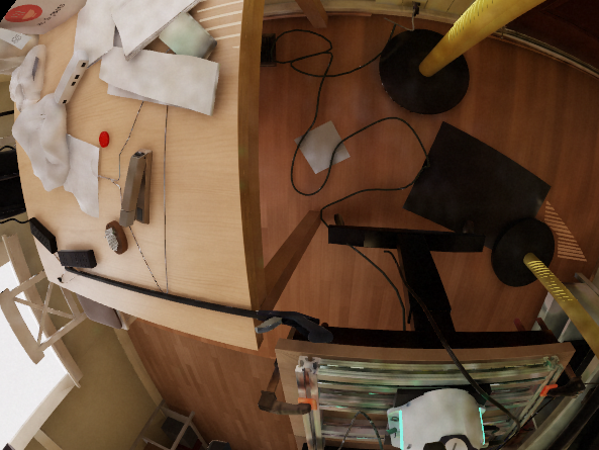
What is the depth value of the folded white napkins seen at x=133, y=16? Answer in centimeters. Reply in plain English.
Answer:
The range from the camera to the folded white napkins seen at x=133, y=16 is 32.9 cm.
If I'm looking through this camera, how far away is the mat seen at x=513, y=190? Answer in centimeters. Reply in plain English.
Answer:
The distance from the camera to the mat seen at x=513, y=190 is 91.2 cm.
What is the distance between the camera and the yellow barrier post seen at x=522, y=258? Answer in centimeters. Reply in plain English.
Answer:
From the lens, the yellow barrier post seen at x=522, y=258 is about 92.4 cm away.
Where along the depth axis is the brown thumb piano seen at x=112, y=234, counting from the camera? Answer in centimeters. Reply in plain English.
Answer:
Looking through the camera, the brown thumb piano seen at x=112, y=234 is about 48.0 cm away.
